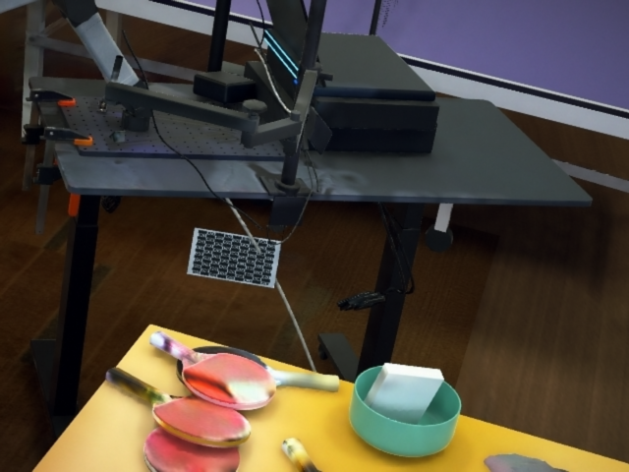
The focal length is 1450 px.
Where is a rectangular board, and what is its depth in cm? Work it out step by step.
Position in the image: (207, 255)
Endpoints: (190, 250), (277, 264)
Size in the image = √((277 - 190)² + (264 - 250)²) = 88 px
True size ≈ 22.6 cm
Depth = focal length · true size / size in the image = 1450 · 22.6 / 88 = 372.4 cm
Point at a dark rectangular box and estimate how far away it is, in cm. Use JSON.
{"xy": [415, 126], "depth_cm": 325.2}
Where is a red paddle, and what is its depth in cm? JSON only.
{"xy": [176, 418], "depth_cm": 219.4}
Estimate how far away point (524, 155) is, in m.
3.46
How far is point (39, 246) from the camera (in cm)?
427.2
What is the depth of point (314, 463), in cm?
221.1
